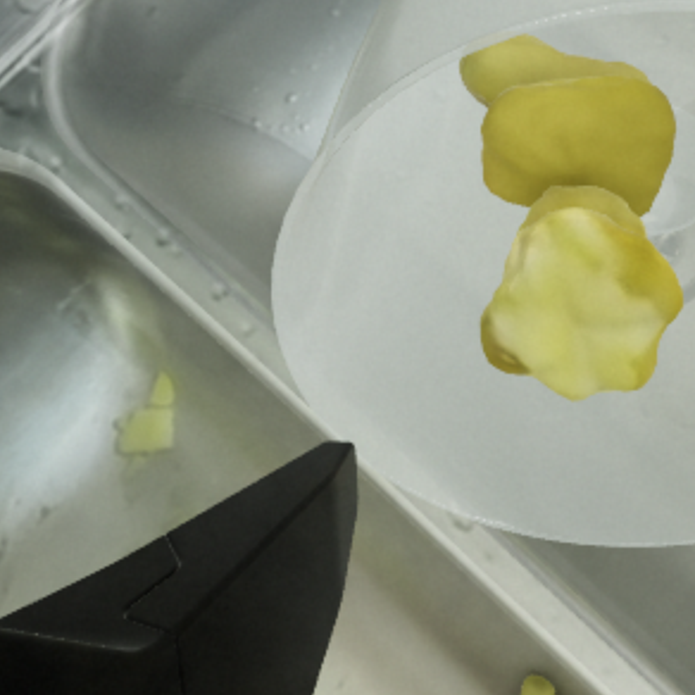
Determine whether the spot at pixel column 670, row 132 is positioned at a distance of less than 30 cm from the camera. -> yes
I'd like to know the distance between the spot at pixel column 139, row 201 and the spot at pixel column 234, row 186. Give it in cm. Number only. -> 14.1
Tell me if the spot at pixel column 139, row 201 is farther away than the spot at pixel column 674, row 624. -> no
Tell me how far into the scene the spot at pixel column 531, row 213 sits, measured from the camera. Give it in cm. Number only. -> 21.1
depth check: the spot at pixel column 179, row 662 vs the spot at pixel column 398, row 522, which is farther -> spot at pixel column 398, row 522
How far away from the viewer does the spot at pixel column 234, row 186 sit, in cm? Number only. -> 42.6
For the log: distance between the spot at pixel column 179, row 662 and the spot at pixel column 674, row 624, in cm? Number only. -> 34.6
